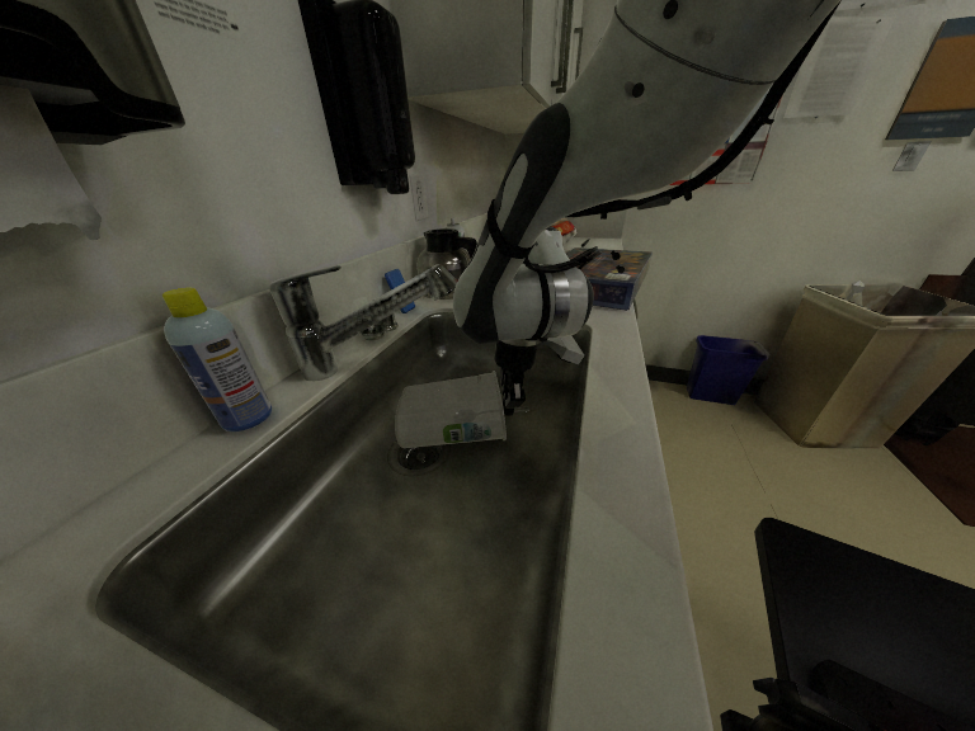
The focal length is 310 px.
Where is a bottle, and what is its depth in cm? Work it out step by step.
Pixel: (201, 335)
Opposite edges: (191, 316), (247, 428)
Size in pixels = sqrt((247 - 191)**2 + (428 - 316)**2) = 125 px
Real size ~ 16.6 cm
Depth = focal length * real size / size in pixels = 310 * 16.6 / 125 = 41.2 cm
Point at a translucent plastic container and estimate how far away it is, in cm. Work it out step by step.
Pixel: (446, 418)
Opposite edges: (396, 414), (502, 405)
Size in pixels = sqrt((502 - 396)**2 + (414 - 405)**2) = 106 px
Real size ~ 19.8 cm
Depth = focal length * real size / size in pixels = 310 * 19.8 / 106 = 57.9 cm
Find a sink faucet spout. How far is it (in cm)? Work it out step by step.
Pixel: (410, 289)
Opposite edges: (318, 347), (451, 274)
Size in pixels = sqrt((451 - 318)**2 + (347 - 274)**2) = 152 px
Real size ~ 26.1 cm
Depth = focal length * real size / size in pixels = 310 * 26.1 / 152 = 53.2 cm
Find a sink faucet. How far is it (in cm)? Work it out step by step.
Pixel: (295, 287)
Opposite edges: (303, 272), (318, 332)
Size in pixels = sqrt((318 - 303)**2 + (332 - 272)**2) = 62 px
Real size ~ 10.1 cm
Depth = focal length * real size / size in pixels = 310 * 10.1 / 62 = 50.5 cm
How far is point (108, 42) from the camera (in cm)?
20.0
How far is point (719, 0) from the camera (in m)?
0.150
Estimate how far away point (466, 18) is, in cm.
67.6
